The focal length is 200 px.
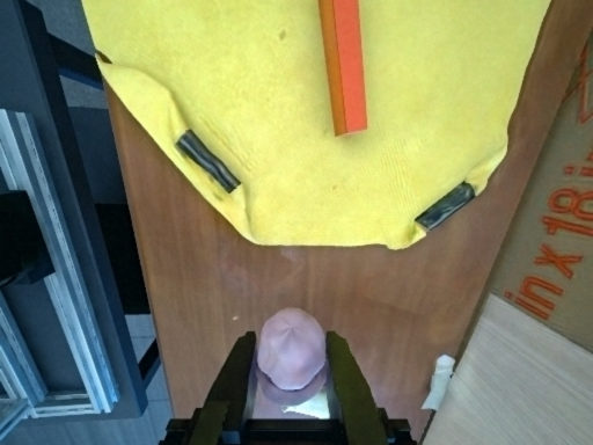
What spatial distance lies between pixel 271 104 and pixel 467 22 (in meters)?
0.141

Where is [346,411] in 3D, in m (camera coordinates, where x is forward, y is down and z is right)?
(0.078, 0.074, 0.020)

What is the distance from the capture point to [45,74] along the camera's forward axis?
0.181 meters

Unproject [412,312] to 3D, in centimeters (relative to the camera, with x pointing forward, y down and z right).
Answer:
(21.4, 9.6, 12.5)

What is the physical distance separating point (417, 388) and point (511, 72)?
1.118 feet

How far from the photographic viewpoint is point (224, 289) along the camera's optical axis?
0.611 ft

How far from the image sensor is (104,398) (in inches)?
10.72

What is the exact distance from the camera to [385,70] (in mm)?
138

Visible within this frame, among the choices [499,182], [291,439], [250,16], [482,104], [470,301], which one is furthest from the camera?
[470,301]

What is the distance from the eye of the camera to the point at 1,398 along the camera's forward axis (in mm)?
274

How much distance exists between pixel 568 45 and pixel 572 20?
0.015 metres

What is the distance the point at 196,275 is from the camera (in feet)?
0.588

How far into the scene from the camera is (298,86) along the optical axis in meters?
0.137

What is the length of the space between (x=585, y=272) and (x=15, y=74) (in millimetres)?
488

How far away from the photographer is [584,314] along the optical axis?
14.9cm

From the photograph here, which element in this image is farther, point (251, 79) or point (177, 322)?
point (177, 322)
